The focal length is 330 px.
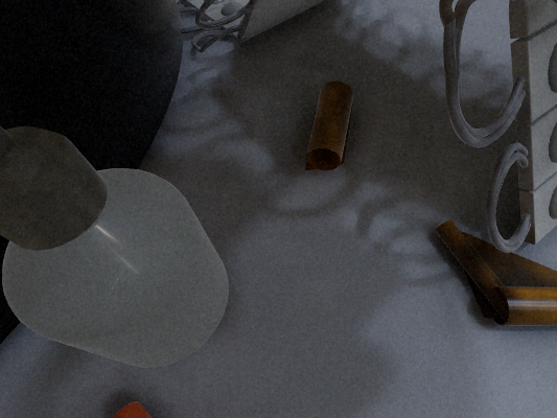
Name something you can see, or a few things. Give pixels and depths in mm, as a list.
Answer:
- white glue bottle (123, 305): 61 mm

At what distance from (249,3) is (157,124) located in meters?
0.07

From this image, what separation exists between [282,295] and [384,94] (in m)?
0.10

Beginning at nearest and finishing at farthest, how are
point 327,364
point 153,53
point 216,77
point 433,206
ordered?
point 327,364
point 433,206
point 153,53
point 216,77

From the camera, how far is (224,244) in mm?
114

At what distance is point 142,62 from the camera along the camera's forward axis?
0.13 m

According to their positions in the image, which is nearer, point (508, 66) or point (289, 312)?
point (289, 312)

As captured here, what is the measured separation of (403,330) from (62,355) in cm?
10.1

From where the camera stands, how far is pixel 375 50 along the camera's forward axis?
0.551ft

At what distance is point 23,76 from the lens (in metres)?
0.09

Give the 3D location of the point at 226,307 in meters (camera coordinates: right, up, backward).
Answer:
(-0.016, -0.031, -0.102)

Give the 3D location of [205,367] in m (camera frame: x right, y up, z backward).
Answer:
(-0.021, -0.045, -0.093)

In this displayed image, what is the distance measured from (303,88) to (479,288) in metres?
0.11

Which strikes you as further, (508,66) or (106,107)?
(508,66)

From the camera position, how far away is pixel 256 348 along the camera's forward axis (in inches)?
3.73

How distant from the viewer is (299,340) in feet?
0.31

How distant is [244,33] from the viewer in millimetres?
171

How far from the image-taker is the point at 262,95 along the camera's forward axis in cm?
15.7
